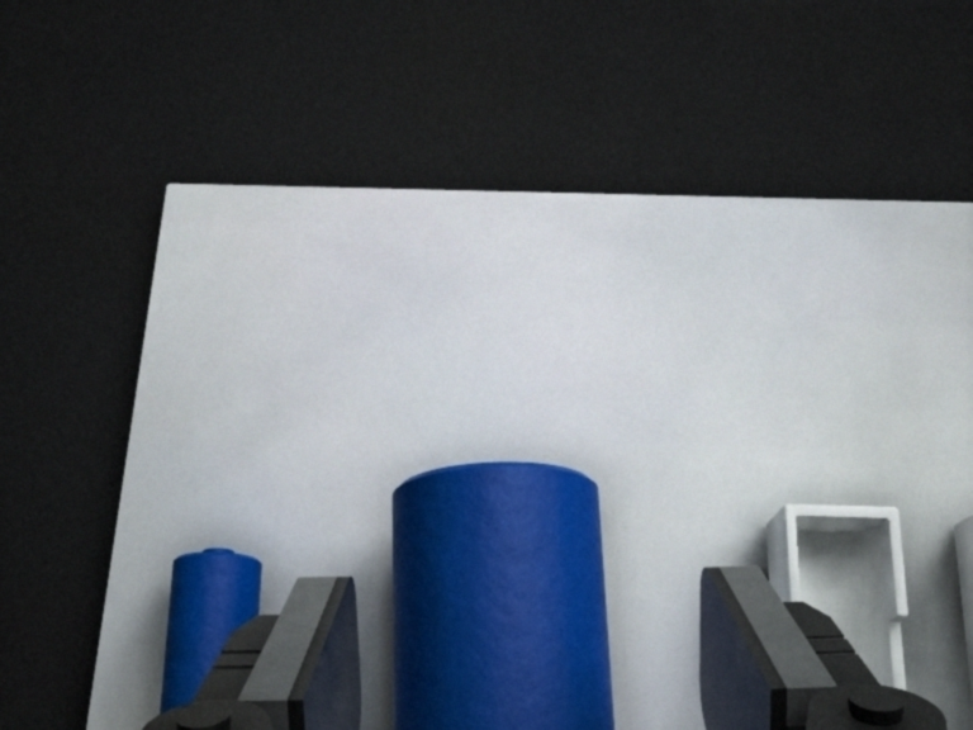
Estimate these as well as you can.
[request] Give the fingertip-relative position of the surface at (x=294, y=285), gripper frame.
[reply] Left 4.2 cm, up 3.8 cm and forward 7.7 cm.
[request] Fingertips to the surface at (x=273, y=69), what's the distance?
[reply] 14.4 cm.
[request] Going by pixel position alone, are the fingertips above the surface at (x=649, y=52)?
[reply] No.
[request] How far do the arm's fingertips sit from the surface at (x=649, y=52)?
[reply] 14.1 cm.
